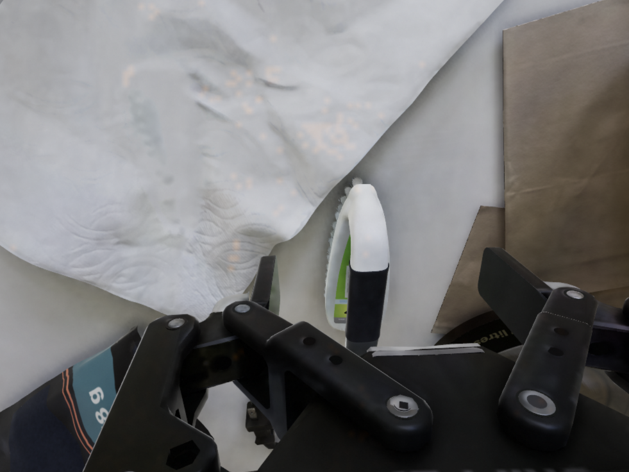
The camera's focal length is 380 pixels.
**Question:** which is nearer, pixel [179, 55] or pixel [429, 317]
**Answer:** Pixel [179, 55], I think.

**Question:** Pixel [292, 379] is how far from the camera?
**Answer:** Roughly 94 mm.

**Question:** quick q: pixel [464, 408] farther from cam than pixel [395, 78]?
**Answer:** No

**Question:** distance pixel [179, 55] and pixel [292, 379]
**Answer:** Somewhere around 177 mm.

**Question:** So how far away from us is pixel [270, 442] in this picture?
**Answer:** Depth: 329 mm.

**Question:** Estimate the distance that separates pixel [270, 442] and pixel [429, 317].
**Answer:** 177 mm or so.

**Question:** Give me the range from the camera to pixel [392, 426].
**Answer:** That's 68 mm.

